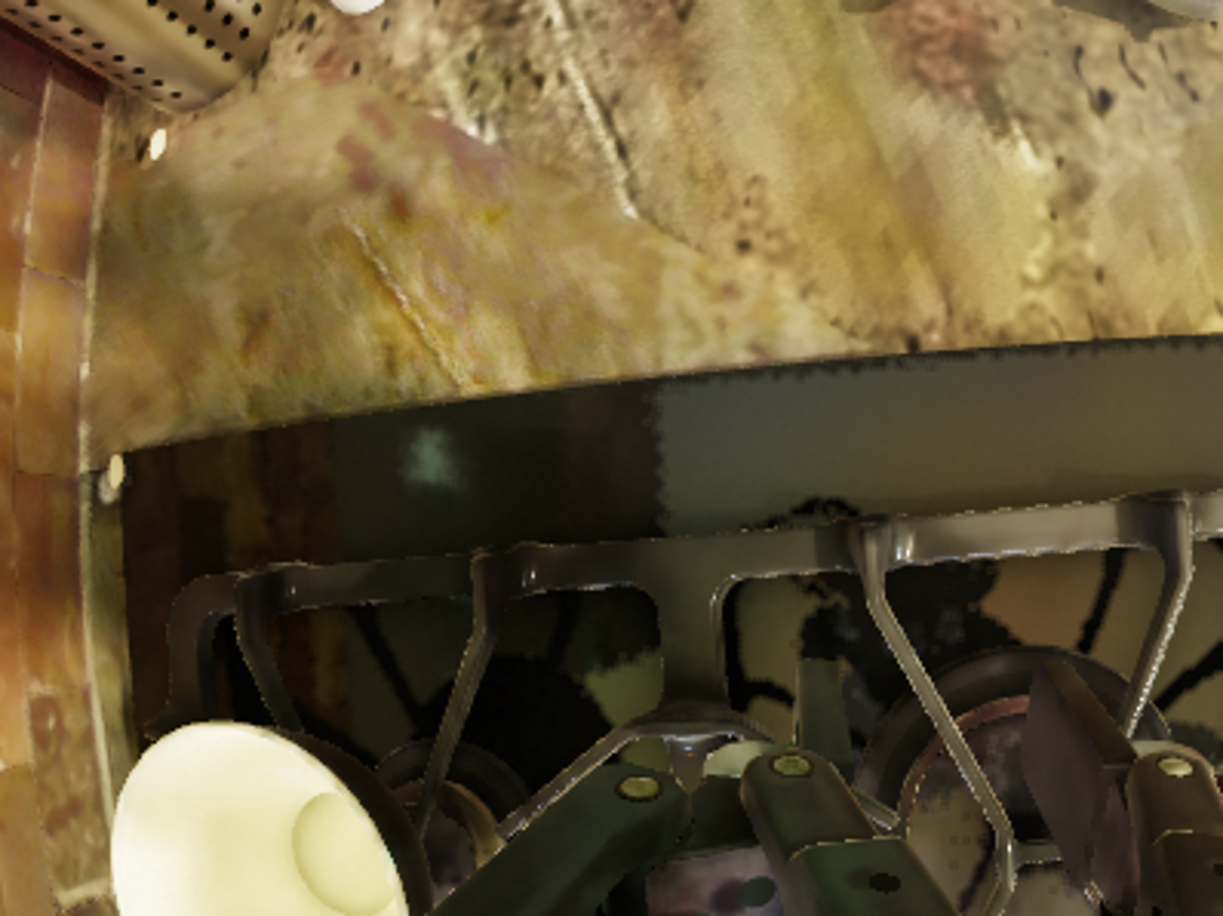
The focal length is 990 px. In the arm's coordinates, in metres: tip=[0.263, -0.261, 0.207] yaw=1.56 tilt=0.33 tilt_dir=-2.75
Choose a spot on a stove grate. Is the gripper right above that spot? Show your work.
Stove grate: at (689, 643)
Spot straight below the gripper: (906, 630)
Gap right in the picture ~ -0.074 m
Gap up in the picture ~ -0.007 m
Picture right, in the arm's axes = (cos(yaw), sin(yaw)) = (cos(1.56), sin(1.56)) = (0.011, 1.000)
Picture up, in the arm's axes = (-sin(yaw), cos(yaw)) = (-1.000, 0.011)
Move = gap right * picture right + gap up * picture up = -0.074 * (0.011, 1.000) + (-0.007) * (-1.000, 0.011) = (0.006, -0.074) m
Target = tip + move = (0.263, -0.261) + (0.006, -0.074) = (0.269, -0.335) m
Length of the move = sqrt(0.006**2 + (-0.074)**2) = 0.074 m
Lined up (within 0.02 m)? 0.074 >= 0.02, so no
